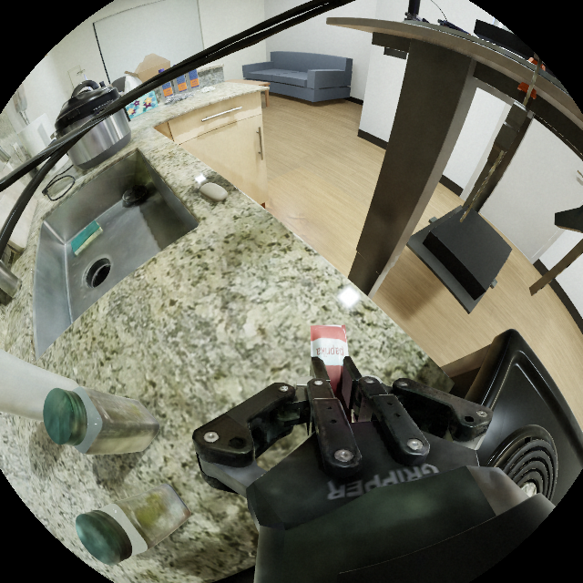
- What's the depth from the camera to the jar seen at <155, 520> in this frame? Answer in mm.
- The depth is 98 millimeters.
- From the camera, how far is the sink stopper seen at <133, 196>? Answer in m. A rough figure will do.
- It's roughly 0.58 meters from the lens.
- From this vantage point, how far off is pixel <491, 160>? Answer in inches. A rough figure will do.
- It's 8 inches away.
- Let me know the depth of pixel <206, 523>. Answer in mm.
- Around 142 millimeters.
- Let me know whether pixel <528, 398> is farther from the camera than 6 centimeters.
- yes
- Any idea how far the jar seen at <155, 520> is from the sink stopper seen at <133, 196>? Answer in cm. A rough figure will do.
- Close to 78 centimeters.
